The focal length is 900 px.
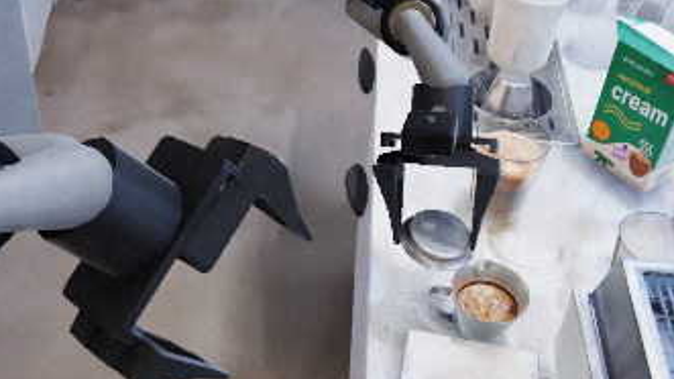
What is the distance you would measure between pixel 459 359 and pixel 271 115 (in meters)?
1.710

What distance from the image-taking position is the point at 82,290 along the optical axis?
1.557ft

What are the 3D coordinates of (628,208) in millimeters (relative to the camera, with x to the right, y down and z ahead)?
(326, 21, 1006)

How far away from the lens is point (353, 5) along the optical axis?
0.816 meters

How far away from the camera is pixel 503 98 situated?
1.113 meters

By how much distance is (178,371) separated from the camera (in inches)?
18.68

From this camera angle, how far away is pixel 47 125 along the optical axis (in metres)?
2.349

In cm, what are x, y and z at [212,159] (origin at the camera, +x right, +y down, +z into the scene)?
(-6.3, -1.5, 46.2)

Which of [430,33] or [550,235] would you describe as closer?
[430,33]

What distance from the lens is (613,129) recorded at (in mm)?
1022

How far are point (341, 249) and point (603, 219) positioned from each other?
3.804 ft

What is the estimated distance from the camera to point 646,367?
0.641 m

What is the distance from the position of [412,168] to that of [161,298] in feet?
3.525

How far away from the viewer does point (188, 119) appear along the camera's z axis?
2415 mm

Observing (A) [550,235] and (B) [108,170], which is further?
(A) [550,235]

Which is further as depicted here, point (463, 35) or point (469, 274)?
point (463, 35)

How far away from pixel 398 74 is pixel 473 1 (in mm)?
214
